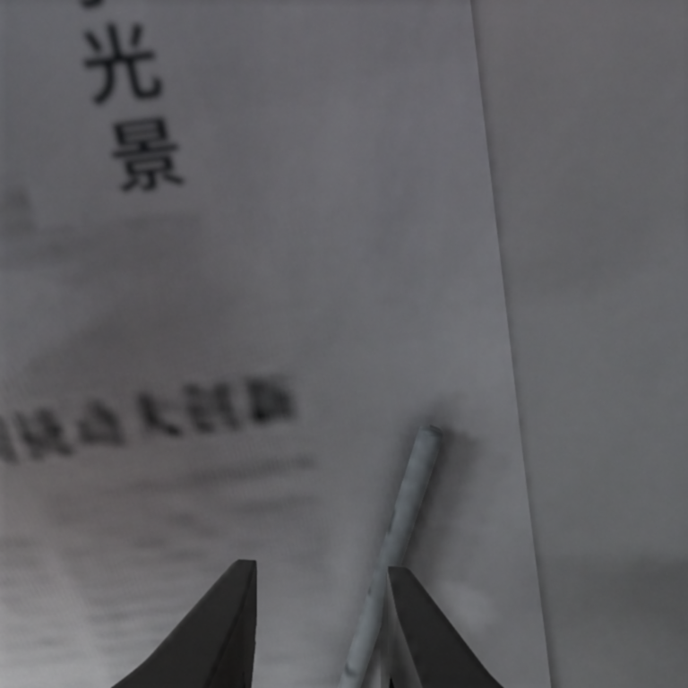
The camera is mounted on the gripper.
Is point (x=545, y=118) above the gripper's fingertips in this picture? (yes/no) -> yes
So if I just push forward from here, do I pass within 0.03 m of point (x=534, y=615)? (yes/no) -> no
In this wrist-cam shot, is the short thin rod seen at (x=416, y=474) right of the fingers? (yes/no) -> yes
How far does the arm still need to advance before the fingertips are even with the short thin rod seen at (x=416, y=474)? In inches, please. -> roughly 1.2 in
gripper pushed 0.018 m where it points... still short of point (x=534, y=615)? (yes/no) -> yes
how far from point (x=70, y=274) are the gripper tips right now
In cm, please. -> roughly 6.5 cm
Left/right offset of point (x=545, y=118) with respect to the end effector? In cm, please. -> right 3.4 cm
